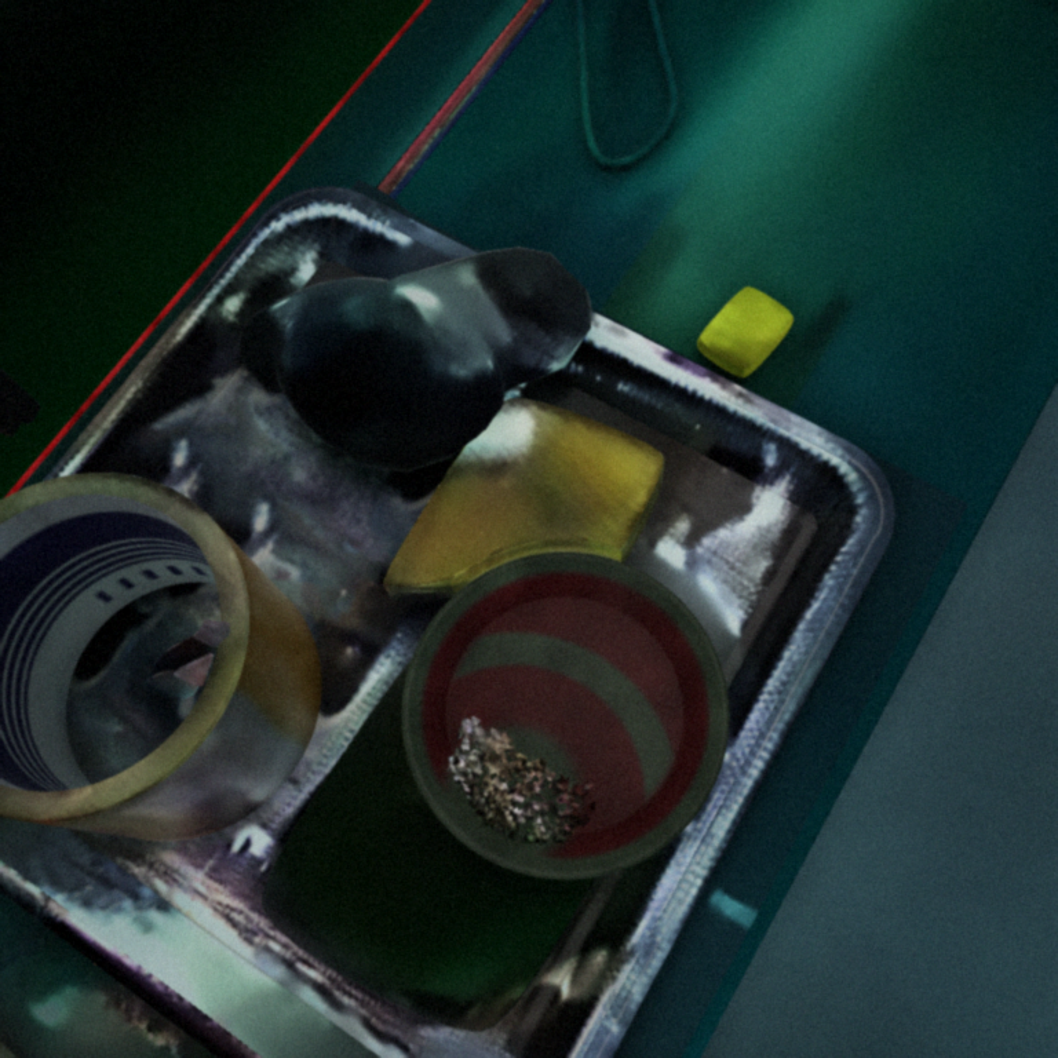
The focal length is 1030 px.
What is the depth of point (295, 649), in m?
0.295
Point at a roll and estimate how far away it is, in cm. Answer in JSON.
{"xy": [47, 555], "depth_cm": 28.7}
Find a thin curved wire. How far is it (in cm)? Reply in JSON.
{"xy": [586, 99], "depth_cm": 40.2}
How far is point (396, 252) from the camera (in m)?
0.364
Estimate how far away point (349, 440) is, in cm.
32.7
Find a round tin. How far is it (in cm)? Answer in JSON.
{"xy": [617, 723], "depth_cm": 30.9}
